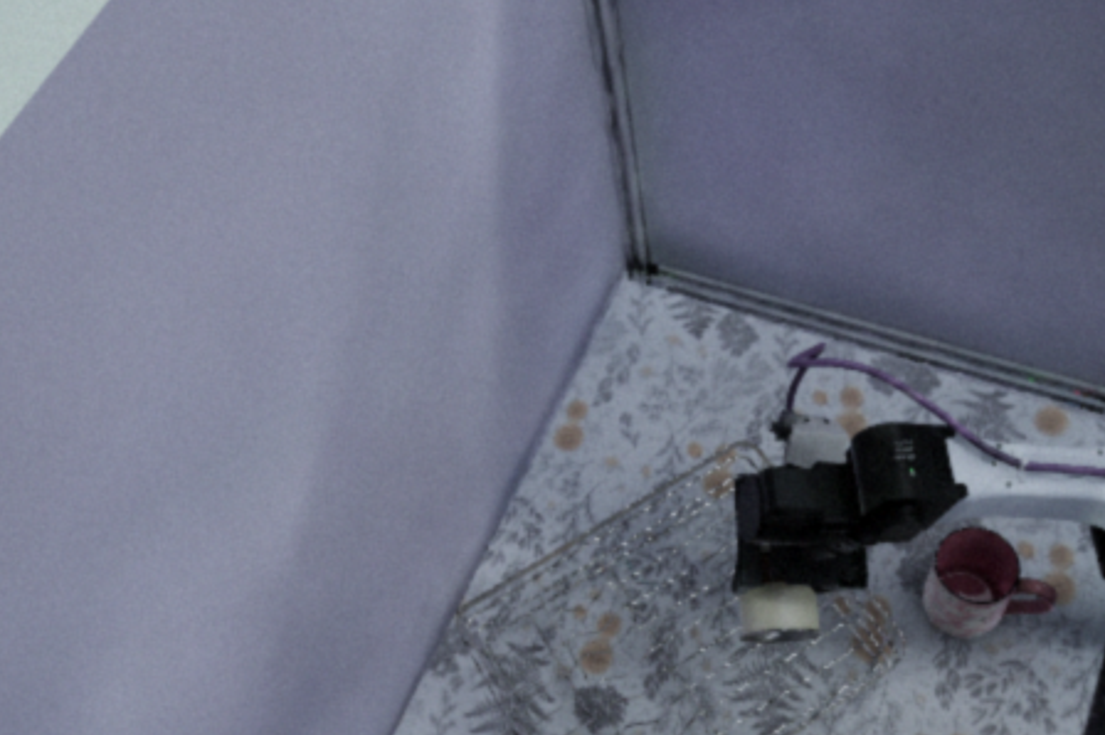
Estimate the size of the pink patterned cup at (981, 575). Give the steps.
Physical size: about 10.6 cm
Edges: (965, 527), (997, 621)
Apparent size = sqrt((997 - 965)^2 + (621 - 527)^2) = 99 px
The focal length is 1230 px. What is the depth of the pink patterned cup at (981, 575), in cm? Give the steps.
Depth = focal length * physical size / apparent size = 1230 * 10.6 / 99 = 131.7 cm
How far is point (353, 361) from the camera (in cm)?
108.4
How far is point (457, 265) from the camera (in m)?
1.224
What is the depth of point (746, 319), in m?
1.638
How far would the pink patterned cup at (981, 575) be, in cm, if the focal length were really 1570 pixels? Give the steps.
Depth = focal length * physical size / apparent size = 1570 * 10.6 / 99 = 168.1 cm
